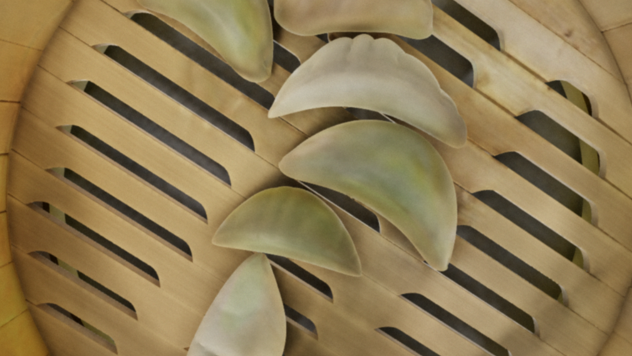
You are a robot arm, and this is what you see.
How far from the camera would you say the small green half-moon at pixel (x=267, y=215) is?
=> Looks like 128 mm.
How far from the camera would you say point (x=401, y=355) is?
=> Looks like 154 mm.
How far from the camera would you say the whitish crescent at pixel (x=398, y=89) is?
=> Looks like 115 mm.
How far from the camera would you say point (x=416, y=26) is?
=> Looks like 130 mm.
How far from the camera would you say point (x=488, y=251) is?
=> Looks like 177 mm.
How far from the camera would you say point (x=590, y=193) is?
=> Looks like 148 mm.
